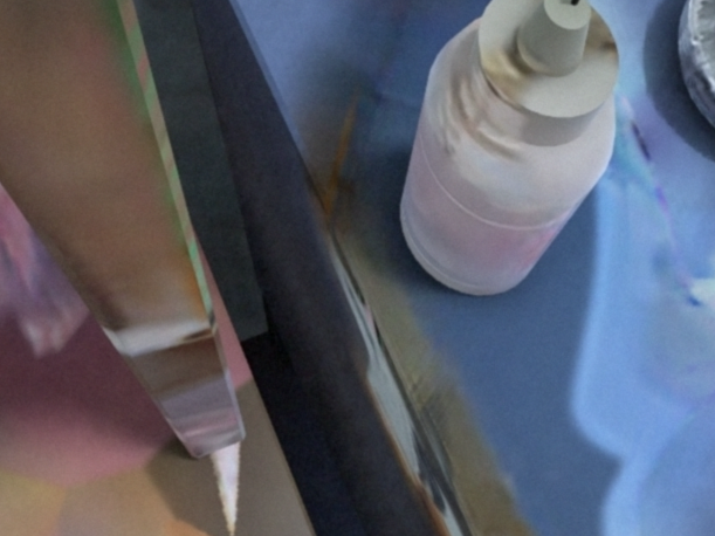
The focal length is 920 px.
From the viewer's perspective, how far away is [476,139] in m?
0.192

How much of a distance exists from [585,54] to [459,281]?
0.304ft

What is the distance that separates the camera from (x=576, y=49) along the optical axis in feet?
0.563

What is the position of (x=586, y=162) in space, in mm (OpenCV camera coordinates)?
(46, -21, 192)

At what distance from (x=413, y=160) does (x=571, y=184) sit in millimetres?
50

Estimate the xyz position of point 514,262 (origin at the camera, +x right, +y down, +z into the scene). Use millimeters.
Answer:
(40, -1, 239)

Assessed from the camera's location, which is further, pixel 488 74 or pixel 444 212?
pixel 444 212

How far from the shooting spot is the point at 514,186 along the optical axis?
0.640 feet

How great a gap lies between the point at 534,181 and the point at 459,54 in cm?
3.1

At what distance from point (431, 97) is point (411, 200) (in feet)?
0.160

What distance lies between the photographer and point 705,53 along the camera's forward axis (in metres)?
0.266

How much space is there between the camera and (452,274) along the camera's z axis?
257 millimetres

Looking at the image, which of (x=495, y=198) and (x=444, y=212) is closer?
(x=495, y=198)

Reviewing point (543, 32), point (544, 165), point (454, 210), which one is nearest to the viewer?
point (543, 32)

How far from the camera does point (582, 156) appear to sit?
0.627ft

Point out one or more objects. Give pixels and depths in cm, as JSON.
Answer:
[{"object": "squeeze bottle", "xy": [521, 74], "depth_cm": 17.8}]

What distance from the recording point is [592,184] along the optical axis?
0.200m

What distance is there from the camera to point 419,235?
0.835ft
